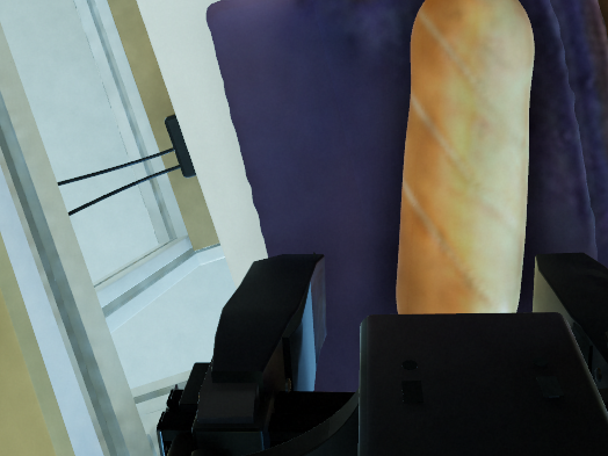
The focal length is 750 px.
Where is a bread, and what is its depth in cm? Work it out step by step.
Pixel: (468, 51)
Edges: (405, 144), (528, 152)
Span in pixels = sqrt((528 - 405)**2 + (152 - 144)**2) = 123 px
Physical span ~ 3.1 cm
Depth = focal length * physical span / span in pixels = 750 * 3.1 / 123 = 18.9 cm
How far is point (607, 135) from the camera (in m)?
0.21
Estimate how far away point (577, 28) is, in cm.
21.2
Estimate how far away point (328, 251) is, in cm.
21.2
